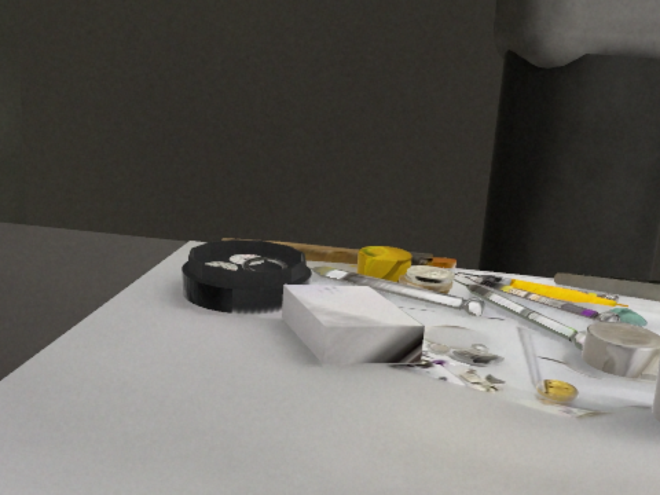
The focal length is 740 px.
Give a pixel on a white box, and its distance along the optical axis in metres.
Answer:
(322, 310), 0.311 metres

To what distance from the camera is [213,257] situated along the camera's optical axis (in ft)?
1.27

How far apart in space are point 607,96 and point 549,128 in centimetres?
5.4

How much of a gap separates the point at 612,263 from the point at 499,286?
31.0cm

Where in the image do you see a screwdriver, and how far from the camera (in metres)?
[470, 304], 0.364 metres

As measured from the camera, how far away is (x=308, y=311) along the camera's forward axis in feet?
1.02

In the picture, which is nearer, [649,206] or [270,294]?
[270,294]

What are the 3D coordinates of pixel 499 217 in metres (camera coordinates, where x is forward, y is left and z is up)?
(0.711, -0.164, 0.029)

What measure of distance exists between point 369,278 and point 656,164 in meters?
0.39

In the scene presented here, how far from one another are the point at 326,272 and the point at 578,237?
0.34m

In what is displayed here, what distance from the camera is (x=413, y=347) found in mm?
301

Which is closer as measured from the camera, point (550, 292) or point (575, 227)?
point (550, 292)

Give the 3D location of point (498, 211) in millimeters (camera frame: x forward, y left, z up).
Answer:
(713, -163, 35)

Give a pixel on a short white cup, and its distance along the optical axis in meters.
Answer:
(611, 338), 0.309 meters

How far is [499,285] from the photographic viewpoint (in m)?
0.41

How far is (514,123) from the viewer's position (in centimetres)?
68.3

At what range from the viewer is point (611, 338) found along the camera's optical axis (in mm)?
309

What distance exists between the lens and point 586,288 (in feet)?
1.37

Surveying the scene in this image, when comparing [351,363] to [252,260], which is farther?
[252,260]

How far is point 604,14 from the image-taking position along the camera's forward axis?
613mm
